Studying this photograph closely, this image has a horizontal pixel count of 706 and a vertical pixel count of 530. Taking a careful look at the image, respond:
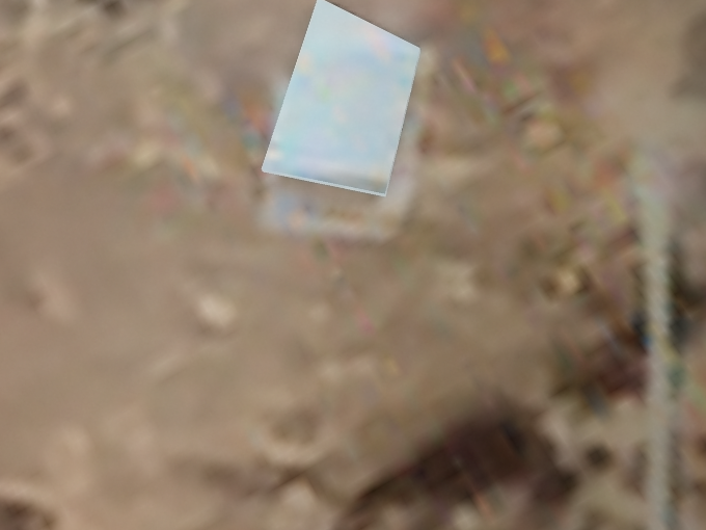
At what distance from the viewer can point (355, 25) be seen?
31.0 cm

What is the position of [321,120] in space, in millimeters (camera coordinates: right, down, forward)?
(-7, -33, 305)

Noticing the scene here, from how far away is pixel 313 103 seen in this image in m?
0.306

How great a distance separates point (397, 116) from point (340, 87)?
0.049 ft

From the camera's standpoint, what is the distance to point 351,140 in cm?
30.3

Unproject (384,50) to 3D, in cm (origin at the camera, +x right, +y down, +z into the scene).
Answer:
(0.7, -4.9, 30.8)

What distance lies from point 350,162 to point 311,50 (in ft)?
0.095

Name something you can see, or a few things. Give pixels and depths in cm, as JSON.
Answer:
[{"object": "pale blue sheet", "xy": [318, 132], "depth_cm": 30.4}]

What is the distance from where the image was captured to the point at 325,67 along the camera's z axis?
1.011ft

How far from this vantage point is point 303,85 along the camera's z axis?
307 mm

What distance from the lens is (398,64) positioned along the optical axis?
0.306 metres

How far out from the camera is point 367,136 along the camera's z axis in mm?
303

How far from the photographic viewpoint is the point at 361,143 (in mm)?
302
